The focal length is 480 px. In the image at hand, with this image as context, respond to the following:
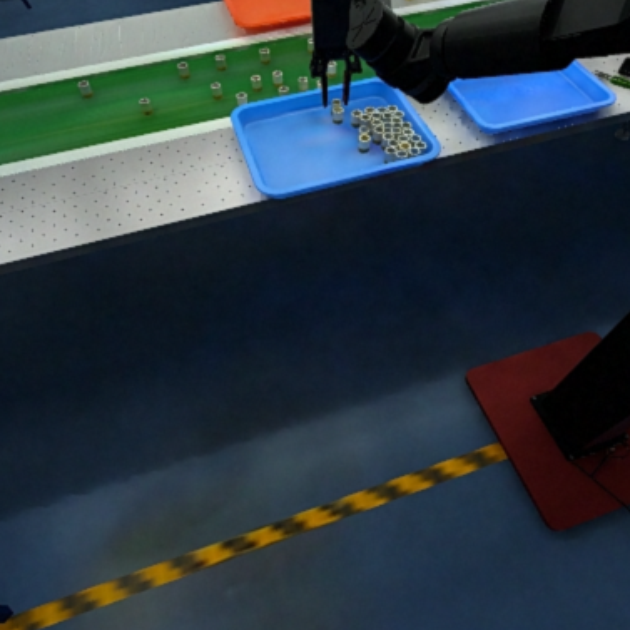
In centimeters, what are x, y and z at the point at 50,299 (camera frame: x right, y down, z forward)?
(-94.0, -5.7, 167.2)

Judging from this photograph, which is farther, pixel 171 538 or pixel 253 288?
pixel 253 288

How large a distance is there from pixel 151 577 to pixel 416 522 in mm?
692

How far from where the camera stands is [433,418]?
1.433m

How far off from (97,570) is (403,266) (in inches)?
51.41

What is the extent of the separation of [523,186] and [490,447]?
3.702 feet

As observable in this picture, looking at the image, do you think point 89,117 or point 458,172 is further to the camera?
point 458,172

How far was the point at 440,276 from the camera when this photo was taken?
1710 millimetres

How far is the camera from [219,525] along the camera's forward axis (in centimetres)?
128.2

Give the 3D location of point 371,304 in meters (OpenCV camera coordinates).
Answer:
(0.196, -0.038, 1.648)

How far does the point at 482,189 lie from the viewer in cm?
194.4

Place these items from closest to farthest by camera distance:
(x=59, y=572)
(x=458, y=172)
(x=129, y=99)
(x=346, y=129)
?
(x=346, y=129) < (x=129, y=99) < (x=59, y=572) < (x=458, y=172)

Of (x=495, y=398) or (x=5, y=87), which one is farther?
(x=495, y=398)

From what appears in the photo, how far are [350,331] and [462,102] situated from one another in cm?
79.6

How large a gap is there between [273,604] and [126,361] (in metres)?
0.829

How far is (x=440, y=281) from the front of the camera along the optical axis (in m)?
1.699

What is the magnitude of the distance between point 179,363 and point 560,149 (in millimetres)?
1833

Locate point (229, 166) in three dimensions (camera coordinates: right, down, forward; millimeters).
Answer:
(-178, -311, 971)

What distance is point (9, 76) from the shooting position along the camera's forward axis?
3.836 ft

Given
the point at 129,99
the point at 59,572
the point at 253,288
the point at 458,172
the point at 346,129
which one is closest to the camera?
the point at 346,129

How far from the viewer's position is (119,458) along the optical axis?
1.376 metres

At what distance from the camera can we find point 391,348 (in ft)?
5.111

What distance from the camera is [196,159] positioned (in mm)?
984
